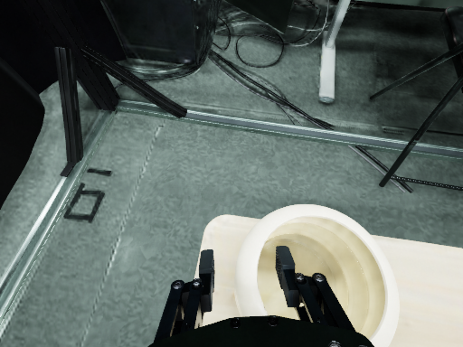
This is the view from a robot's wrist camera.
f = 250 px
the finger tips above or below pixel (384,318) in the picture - above
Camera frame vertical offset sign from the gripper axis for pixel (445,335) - down
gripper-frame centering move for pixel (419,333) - 6 inches to the right / 4 inches down
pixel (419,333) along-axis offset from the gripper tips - 1 inch
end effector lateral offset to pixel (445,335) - 7 inches to the right
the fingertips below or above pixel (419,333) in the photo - above
